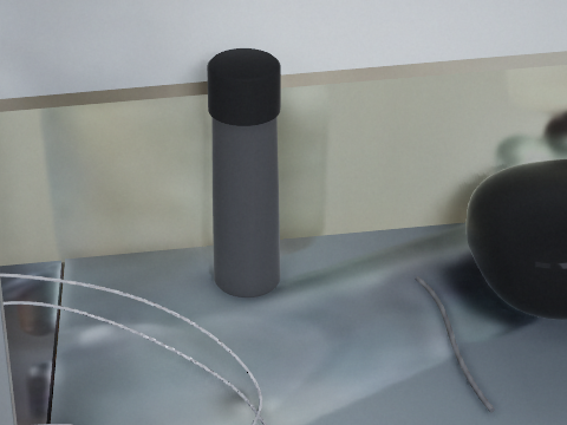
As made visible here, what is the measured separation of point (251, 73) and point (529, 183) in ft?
1.10

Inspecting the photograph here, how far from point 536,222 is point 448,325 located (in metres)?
0.14

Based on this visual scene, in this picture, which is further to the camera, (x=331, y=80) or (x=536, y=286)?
(x=331, y=80)

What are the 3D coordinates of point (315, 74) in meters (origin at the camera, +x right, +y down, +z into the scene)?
(0.036, -0.152, 1.597)

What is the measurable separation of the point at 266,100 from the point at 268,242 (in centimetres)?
17.3

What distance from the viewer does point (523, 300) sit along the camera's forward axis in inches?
59.71

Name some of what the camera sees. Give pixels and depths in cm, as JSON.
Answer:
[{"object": "dark flask", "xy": [230, 106], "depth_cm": 147.5}]

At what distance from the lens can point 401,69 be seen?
1613 millimetres

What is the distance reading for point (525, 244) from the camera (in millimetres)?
1502

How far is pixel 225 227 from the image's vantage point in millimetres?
1558

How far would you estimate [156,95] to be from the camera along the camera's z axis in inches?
61.97

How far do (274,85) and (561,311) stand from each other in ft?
1.25

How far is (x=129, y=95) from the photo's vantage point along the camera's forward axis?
1568 mm

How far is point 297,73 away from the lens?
159.2 centimetres

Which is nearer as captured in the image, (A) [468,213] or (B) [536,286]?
(B) [536,286]

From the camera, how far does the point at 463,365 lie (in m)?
1.49

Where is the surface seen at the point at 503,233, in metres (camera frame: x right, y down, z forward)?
(0.231, 0.022, 1.523)
